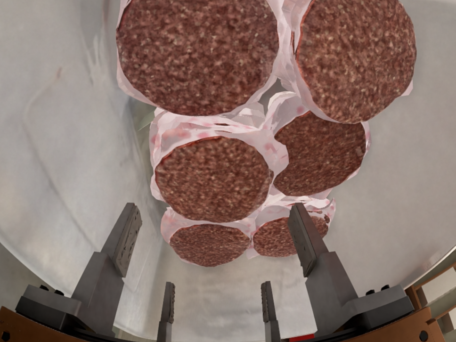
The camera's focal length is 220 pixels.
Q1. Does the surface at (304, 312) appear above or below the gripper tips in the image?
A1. below

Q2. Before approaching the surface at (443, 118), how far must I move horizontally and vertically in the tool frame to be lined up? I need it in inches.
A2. right: 7.5, up: 2.5

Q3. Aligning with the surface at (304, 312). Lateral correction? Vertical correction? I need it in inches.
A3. right: 5.8, down: 10.5

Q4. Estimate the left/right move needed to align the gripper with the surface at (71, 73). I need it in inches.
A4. left: 3.8

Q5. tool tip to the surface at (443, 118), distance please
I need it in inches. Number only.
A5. 7.9

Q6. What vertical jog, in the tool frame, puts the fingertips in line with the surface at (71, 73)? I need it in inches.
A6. up: 3.1

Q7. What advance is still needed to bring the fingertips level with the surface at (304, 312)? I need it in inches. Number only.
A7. 1.5

